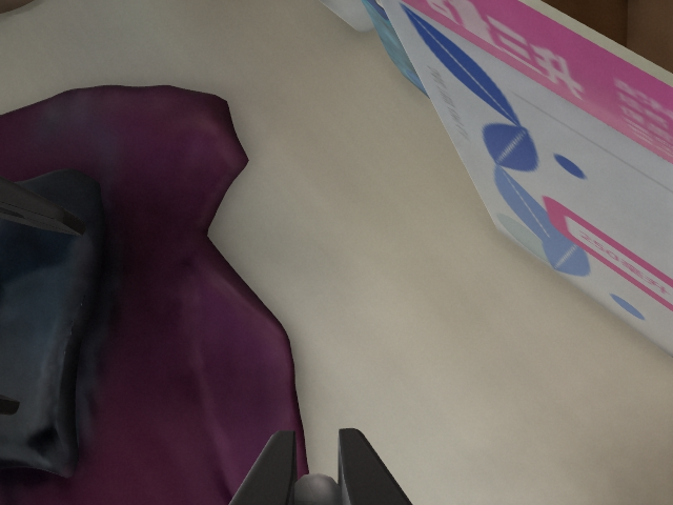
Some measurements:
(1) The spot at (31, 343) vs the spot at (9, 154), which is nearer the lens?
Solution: spot at (31, 343)
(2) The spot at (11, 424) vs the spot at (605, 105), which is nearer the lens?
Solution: spot at (605, 105)
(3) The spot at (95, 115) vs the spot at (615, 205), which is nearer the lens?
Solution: spot at (615, 205)
